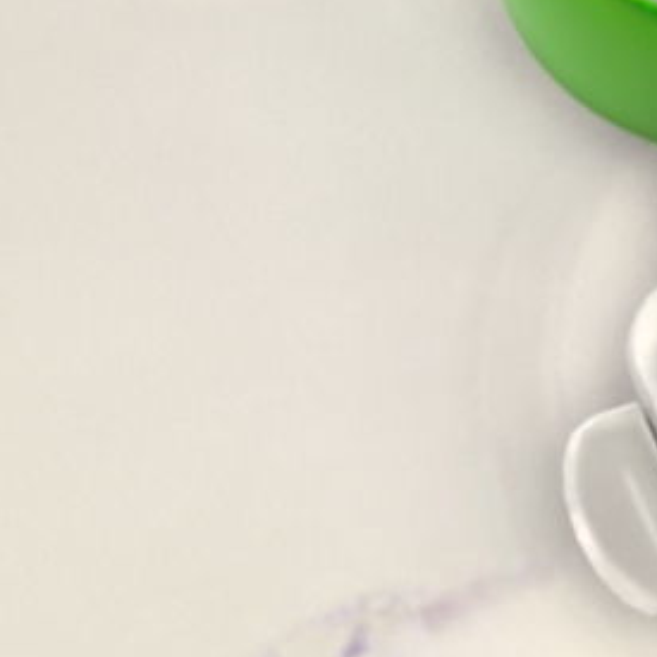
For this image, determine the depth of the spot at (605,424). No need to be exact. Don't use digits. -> eight inches
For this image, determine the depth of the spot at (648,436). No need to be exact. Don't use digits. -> eight inches
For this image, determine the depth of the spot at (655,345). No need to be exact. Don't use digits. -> eight inches
